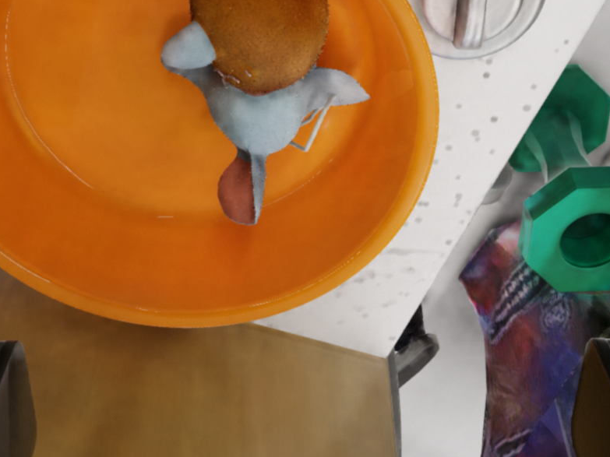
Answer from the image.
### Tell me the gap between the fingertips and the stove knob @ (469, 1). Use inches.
6.6 in

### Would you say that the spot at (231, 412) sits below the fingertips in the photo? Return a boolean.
true

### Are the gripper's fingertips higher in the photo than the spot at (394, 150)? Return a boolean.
false

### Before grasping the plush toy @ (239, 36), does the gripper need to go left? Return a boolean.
true

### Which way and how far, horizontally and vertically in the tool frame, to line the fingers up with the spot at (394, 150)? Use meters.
right: 0.033 m, down: 0.038 m

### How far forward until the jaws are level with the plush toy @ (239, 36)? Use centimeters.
11.5 cm

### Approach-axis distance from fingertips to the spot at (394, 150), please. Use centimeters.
13.6 cm

